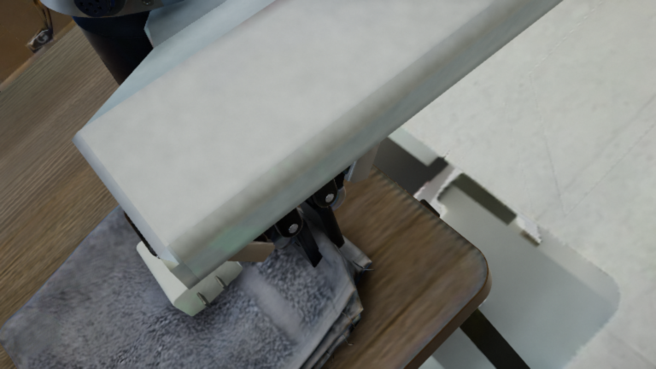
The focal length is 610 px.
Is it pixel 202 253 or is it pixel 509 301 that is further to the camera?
pixel 509 301

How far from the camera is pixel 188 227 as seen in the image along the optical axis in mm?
115

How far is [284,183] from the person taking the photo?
123mm

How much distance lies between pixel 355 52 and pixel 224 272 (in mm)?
218

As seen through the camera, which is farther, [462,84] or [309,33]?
[462,84]

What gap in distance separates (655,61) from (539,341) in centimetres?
56.4

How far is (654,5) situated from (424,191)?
0.571 meters

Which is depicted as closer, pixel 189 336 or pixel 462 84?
pixel 189 336

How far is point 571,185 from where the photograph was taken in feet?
3.472

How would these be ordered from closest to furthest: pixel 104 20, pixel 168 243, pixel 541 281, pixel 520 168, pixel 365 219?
pixel 168 243 < pixel 104 20 < pixel 365 219 < pixel 541 281 < pixel 520 168

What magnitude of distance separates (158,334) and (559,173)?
2.967 feet

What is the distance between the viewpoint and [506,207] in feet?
3.553

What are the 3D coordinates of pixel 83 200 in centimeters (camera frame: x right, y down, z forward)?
(-17.8, 1.1, 44.3)

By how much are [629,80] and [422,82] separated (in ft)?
3.700

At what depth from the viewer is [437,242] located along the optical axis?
0.323m

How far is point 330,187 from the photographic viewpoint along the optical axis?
27.9 centimetres

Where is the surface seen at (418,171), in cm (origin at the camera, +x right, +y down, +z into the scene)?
(17.5, -2.6, 118.8)

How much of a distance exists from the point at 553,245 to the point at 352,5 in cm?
96.9

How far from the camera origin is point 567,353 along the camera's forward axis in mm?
931

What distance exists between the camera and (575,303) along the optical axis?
3.155ft

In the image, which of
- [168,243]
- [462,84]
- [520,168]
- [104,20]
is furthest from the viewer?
[462,84]

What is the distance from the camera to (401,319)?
1.016 ft

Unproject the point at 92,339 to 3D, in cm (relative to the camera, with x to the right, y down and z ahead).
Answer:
(-13.6, 9.0, 35.3)
